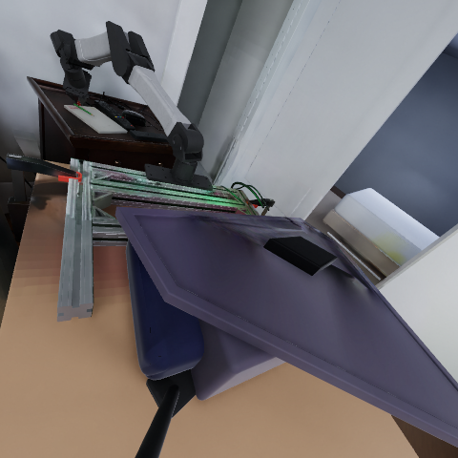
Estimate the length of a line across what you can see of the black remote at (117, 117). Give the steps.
Actual span: about 21.8 cm
Opposite edges: (95, 100), (133, 130)
Span in pixels = sqrt((133 - 95)^2 + (130 - 100)^2) = 48 px
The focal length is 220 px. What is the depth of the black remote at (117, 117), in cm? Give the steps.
Distance from the camera = focal length * actual span / span in pixels = 220 * 21.8 / 48 = 99.9 cm
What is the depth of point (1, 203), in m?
1.114
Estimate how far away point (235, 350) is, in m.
0.271
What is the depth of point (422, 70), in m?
1.301
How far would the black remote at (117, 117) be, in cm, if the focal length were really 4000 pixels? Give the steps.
Distance from the camera = focal length * actual span / span in pixels = 4000 * 21.8 / 48 = 1816.7 cm
